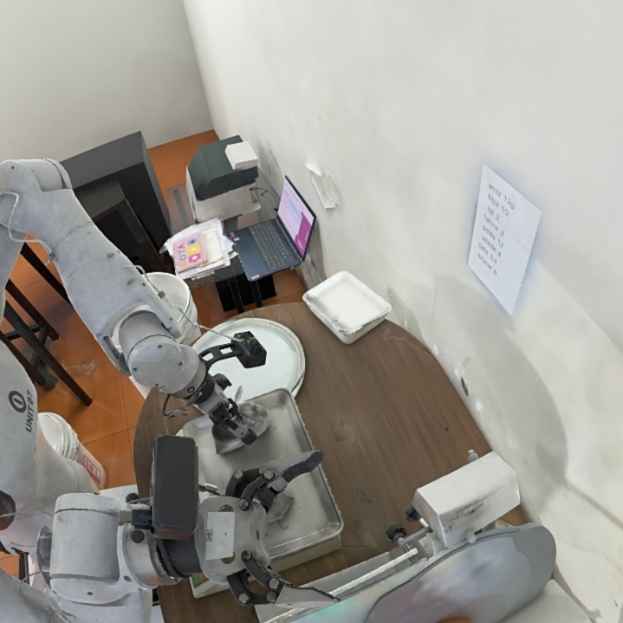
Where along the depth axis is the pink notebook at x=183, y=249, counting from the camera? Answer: 193.8 centimeters
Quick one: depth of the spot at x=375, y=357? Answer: 111.6 centimeters
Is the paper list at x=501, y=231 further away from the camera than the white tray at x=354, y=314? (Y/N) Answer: N
